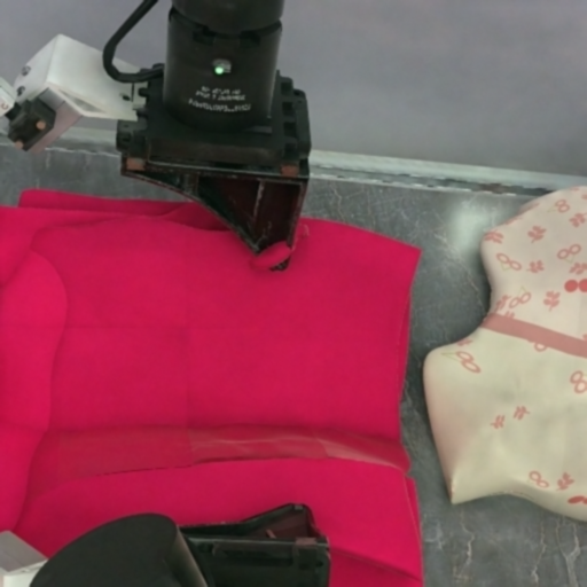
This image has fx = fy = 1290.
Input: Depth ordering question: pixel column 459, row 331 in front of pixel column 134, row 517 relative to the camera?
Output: No.
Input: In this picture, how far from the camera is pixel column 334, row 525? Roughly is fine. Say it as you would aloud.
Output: Sixty-three centimetres.
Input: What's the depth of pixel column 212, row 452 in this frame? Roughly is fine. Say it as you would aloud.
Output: Sixty-six centimetres.
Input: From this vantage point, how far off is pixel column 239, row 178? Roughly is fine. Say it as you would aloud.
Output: Sixty-six centimetres.
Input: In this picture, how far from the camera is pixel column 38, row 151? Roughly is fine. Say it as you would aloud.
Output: Sixty-eight centimetres.
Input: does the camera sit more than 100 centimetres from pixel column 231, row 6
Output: No.
